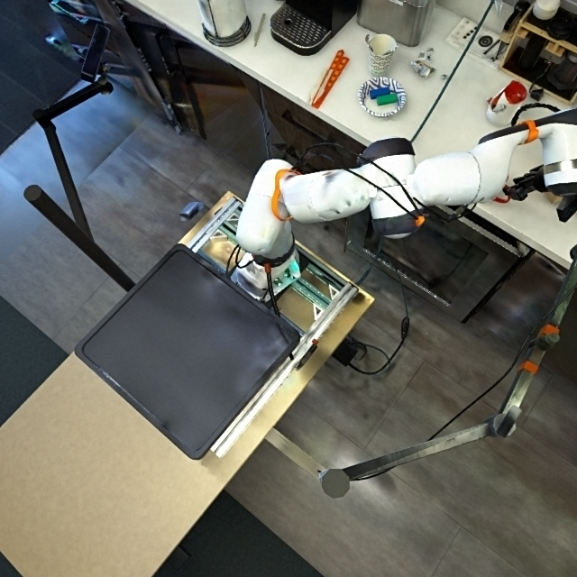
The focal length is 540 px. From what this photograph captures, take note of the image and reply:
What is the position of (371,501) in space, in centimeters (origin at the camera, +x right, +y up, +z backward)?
(33.3, -85.1, -214.6)

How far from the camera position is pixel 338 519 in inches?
83.87

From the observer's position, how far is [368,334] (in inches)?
93.49

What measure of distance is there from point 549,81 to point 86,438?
1797mm

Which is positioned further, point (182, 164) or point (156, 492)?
point (182, 164)

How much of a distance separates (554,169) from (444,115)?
2.042ft

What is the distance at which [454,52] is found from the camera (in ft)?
5.89

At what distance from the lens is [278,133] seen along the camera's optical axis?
2.11m

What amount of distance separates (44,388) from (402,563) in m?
1.47

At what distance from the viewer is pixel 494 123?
1.69m

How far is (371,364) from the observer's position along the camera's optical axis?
7.640 feet

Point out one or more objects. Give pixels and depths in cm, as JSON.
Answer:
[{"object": "drip tray", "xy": [298, 27], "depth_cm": 181.2}]

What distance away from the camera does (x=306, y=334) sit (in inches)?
62.56

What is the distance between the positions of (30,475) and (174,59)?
63.22 inches

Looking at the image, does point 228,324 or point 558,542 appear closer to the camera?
point 228,324

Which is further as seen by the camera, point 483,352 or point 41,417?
point 483,352

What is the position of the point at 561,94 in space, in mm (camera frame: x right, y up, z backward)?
(866, 617, -1708)

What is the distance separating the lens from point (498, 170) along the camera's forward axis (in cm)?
109.3
